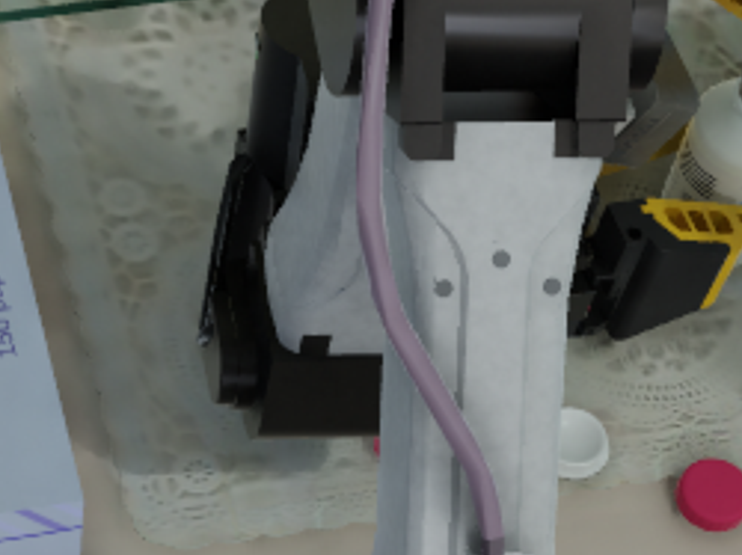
The true width of the pink disc at (704, 500) is 0.03 m.
